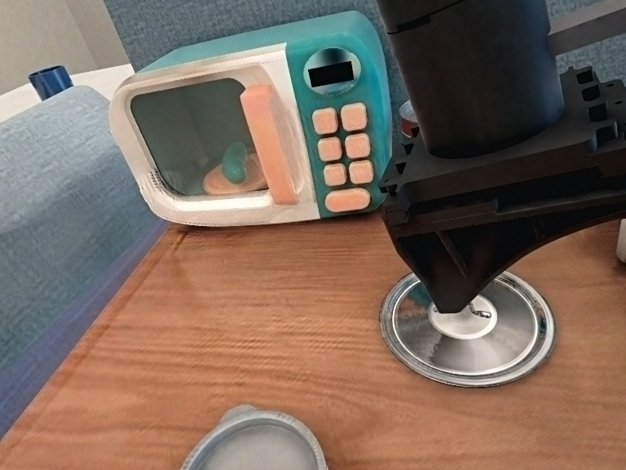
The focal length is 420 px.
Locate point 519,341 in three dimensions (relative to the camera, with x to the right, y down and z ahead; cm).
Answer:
(11.6, 5.9, 23.3)

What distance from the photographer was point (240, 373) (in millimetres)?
257

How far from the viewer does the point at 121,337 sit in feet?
1.005

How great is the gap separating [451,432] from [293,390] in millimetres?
88

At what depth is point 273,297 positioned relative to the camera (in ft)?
1.007

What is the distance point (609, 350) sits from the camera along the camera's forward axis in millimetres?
220

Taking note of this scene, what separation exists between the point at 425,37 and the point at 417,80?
0.017 m

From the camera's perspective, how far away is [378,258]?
0.318 m

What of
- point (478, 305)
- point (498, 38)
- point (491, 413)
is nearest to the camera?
point (498, 38)

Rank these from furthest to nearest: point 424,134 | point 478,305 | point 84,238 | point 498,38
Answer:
1. point 84,238
2. point 478,305
3. point 424,134
4. point 498,38

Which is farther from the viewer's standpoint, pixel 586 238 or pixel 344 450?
pixel 586 238

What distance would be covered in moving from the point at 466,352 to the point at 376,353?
50mm

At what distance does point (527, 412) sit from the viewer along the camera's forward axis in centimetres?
20.2

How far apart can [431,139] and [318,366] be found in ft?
0.484

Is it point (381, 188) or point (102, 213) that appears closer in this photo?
point (381, 188)

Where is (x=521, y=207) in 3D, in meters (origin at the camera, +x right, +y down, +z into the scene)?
(0.083, -0.011, 0.166)

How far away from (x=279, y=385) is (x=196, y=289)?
0.408ft

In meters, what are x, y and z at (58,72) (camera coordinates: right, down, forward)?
(-0.574, -0.366, 0.937)

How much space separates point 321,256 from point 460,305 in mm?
127

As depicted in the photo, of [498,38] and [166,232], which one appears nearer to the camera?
[498,38]

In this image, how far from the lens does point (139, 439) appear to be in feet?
0.770

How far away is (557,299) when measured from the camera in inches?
9.95

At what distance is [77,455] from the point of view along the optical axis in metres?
0.234
